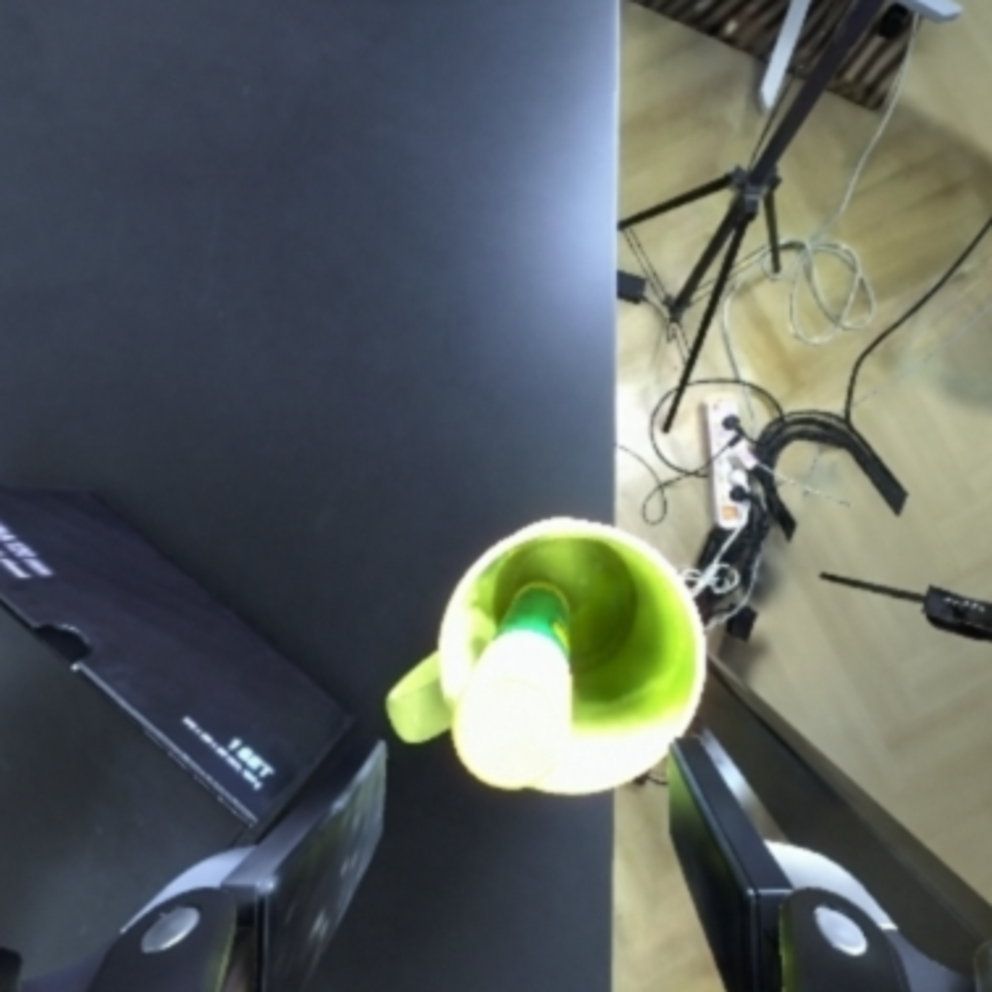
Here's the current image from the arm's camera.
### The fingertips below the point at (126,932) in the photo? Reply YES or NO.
NO.

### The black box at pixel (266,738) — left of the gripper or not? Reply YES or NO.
YES.

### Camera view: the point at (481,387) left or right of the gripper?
Left.

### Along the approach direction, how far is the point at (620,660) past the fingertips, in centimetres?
Around 10 cm.

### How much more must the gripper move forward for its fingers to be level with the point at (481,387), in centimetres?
Around 13 cm.

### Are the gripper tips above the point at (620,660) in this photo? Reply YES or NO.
NO.

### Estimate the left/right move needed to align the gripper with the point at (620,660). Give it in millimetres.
Right 39 mm.

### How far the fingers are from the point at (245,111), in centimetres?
Around 37 cm.

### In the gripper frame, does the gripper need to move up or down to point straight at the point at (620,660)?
Down.

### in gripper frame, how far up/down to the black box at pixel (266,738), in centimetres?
Down 4 cm.

